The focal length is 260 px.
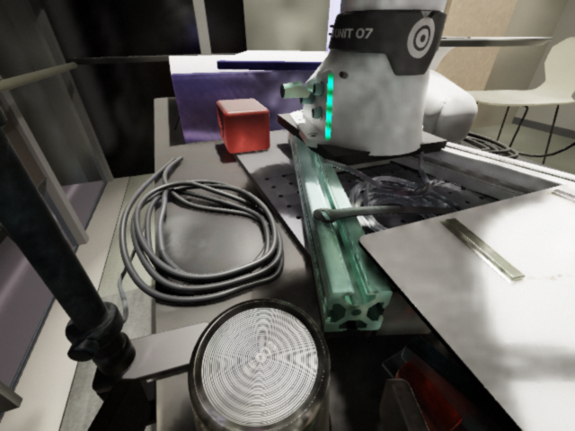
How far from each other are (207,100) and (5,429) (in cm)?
127.1

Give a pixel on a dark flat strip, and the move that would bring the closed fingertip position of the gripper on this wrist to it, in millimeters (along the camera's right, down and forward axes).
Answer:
(411, 209), offset (123, -64, 137)

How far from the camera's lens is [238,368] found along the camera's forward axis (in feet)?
0.34

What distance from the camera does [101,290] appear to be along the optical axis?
1.36m

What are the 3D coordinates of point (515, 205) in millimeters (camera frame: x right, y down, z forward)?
(192, -9, 223)

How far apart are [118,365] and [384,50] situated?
0.34 metres

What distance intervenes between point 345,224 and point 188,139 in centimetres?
41.0

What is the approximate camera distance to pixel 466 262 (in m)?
0.17

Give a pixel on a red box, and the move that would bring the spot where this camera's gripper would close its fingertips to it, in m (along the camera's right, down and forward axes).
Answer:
(244, 131), offset (-0.060, -0.194, 0.321)

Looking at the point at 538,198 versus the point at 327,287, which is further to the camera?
the point at 538,198

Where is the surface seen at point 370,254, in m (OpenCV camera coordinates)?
(0.054, 0.025, 0.172)

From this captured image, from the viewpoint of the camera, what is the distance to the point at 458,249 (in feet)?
0.58

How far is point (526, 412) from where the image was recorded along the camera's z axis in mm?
104

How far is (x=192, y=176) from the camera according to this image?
0.40m

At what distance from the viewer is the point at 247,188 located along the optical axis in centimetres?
36.8

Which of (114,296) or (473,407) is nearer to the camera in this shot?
(473,407)

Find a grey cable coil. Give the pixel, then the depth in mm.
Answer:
(396,191), 267 mm

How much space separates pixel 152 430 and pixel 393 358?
106.8 centimetres

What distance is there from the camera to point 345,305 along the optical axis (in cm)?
16.4

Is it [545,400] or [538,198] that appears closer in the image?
[545,400]

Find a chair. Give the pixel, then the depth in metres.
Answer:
(526,102), 1.443 metres
